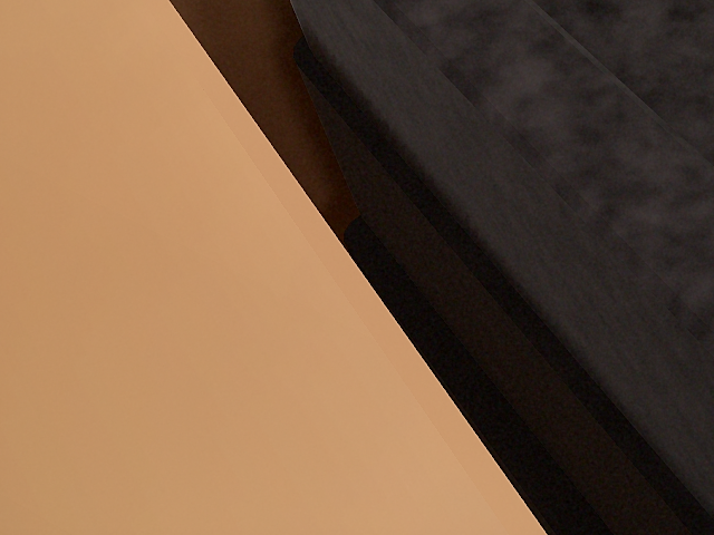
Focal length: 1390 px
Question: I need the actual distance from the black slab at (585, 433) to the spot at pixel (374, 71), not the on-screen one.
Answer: About 9.3 cm

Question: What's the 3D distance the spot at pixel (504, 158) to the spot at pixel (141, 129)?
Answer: About 7.8 cm

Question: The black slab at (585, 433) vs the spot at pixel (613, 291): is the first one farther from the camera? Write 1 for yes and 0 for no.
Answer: 1

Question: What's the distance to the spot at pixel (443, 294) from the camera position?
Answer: About 37.0 cm

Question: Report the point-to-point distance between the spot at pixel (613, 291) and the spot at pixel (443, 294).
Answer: About 13.1 cm

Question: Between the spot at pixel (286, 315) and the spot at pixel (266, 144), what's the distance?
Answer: About 3.0 cm

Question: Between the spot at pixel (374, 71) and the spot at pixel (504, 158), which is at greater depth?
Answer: The spot at pixel (374, 71)

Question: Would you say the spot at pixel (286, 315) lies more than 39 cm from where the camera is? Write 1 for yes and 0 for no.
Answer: 0

